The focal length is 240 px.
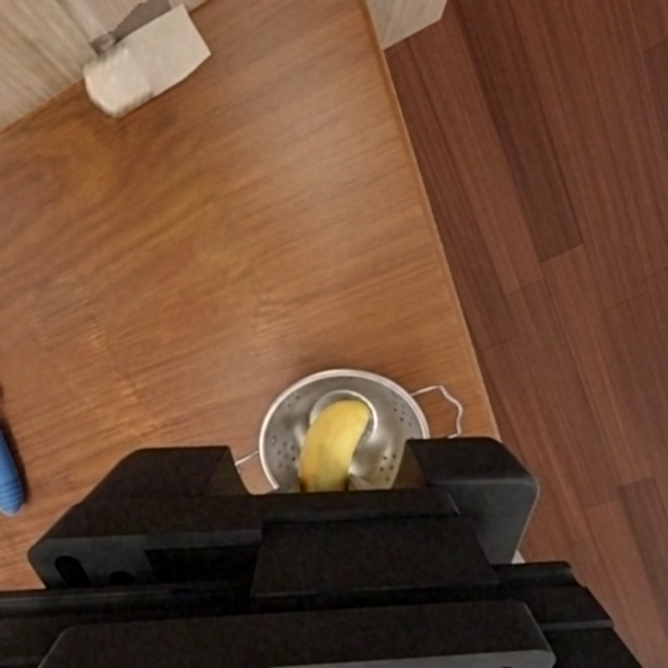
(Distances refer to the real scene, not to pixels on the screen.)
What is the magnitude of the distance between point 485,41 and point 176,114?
0.91 metres

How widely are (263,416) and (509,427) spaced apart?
95.4cm

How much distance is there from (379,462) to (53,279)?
258 mm

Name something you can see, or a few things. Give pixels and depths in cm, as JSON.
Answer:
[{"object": "yellow banana", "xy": [332, 446], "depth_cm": 13.2}]

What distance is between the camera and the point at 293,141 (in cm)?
14.2

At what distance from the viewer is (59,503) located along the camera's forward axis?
0.21 meters

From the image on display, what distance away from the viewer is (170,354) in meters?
0.18

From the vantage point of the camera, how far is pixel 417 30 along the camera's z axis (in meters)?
0.21

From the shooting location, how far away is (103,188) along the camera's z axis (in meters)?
0.15

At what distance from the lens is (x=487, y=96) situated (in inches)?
25.13

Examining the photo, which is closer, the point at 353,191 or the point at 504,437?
the point at 353,191

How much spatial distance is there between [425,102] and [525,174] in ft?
1.10

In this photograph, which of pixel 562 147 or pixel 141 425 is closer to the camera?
pixel 141 425

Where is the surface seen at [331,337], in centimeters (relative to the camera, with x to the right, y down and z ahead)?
(-0.1, 0.3, 16.6)

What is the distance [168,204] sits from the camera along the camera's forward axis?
0.15m

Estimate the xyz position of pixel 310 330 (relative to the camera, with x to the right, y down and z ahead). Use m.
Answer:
(-0.016, -0.002, 0.166)

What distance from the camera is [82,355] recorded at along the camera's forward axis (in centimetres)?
18.1

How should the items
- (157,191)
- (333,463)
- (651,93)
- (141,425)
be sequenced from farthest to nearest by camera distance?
(651,93) > (141,425) > (157,191) > (333,463)
